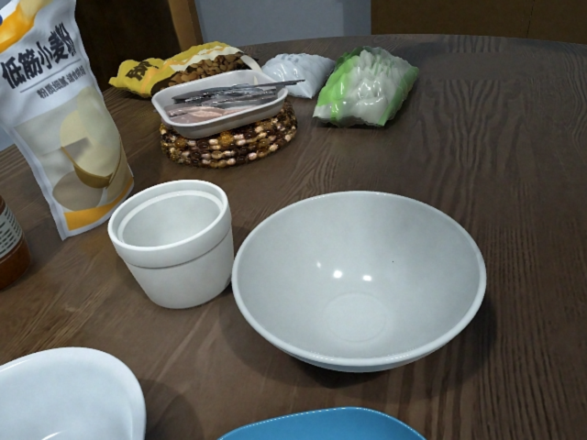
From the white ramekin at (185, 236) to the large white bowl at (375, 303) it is 16.8 cm.
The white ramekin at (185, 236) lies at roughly 36.7 cm from the camera.
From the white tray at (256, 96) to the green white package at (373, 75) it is 14.7 cm.
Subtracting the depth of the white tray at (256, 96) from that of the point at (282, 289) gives -25.3 cm.
